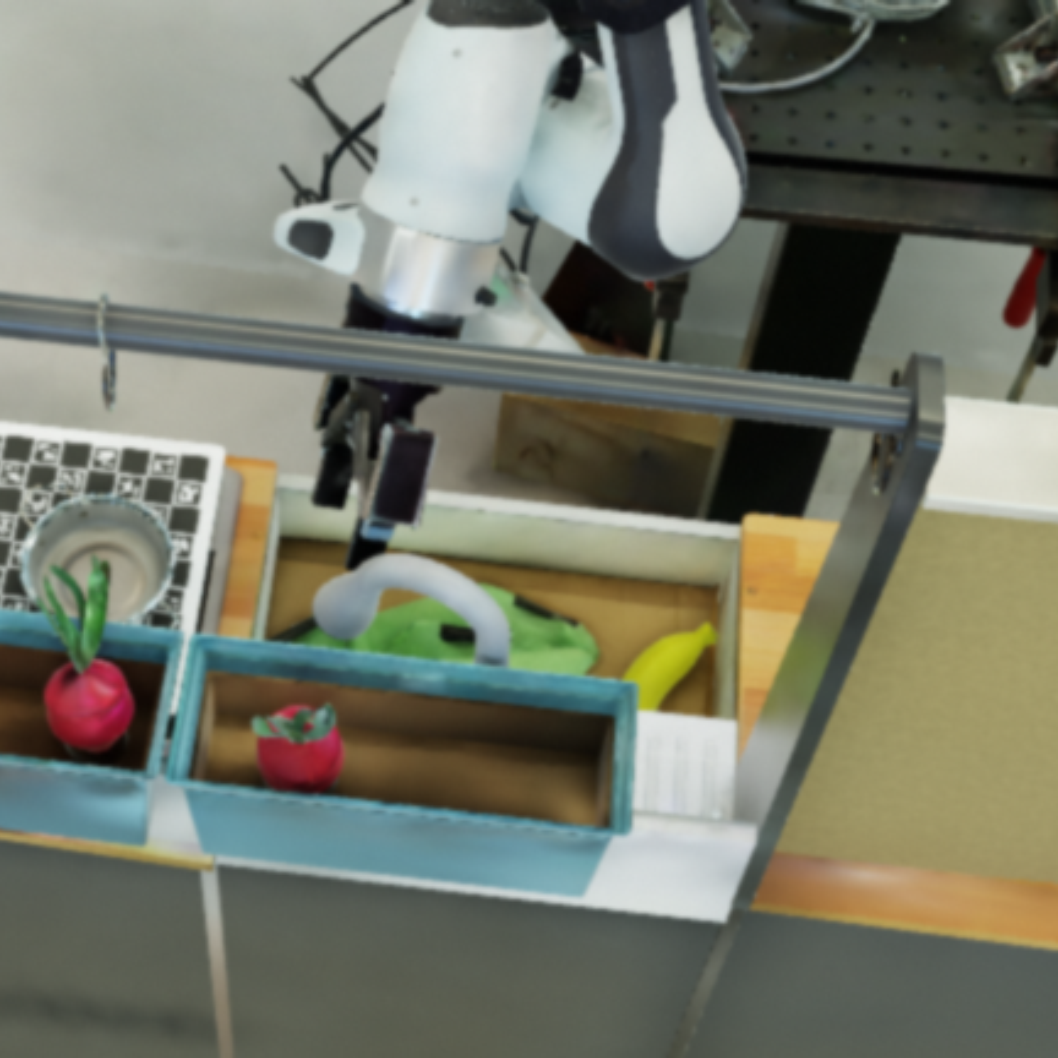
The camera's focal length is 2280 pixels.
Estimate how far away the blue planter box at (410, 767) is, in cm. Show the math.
True size ≈ 26.4 cm
Edge pixels: (171, 741), (634, 792)
Apparent size = √((634 − 171)² + (792 − 741)²) = 466 px
Distance = focal length × true size / apparent size = 2280 × 26.4 / 466 = 129.2 cm
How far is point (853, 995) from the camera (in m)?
1.538
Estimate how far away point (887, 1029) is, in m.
1.584
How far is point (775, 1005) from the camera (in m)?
1.572
